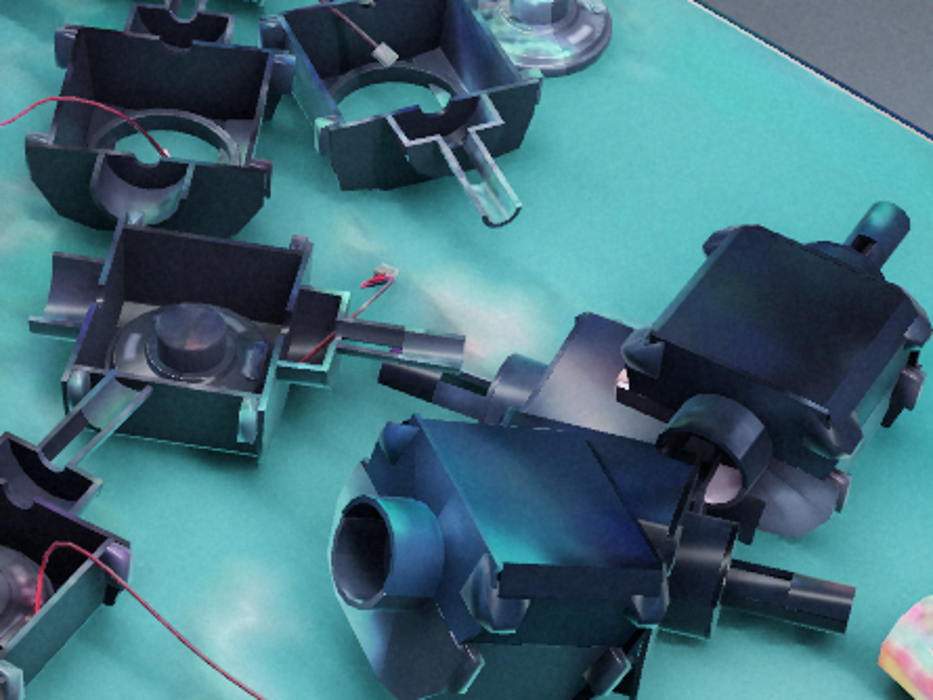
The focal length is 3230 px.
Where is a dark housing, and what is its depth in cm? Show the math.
Position in the image: (533, 545)
Endpoints: (327, 555), (666, 572)
Size in the image = sqrt((666 - 327)^2 + (572 - 555)^2) = 339 px
Real size: about 8.6 cm
Distance from the camera = focal length * real size / size in the image = 3230 * 8.6 / 339 = 81.9 cm
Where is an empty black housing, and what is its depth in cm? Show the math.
Position in the image: (202, 91)
Endpoints: (65, 72), (272, 116)
Size in the image = sqrt((272 - 65)^2 + (116 - 72)^2) = 212 px
Real size: about 6.6 cm
Distance from the camera = focal length * real size / size in the image = 3230 * 6.6 / 212 = 100.6 cm
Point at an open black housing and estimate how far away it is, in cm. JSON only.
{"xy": [51, 531], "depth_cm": 84.5}
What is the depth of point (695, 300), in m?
0.882
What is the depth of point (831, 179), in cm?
100.4
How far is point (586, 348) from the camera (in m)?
0.908
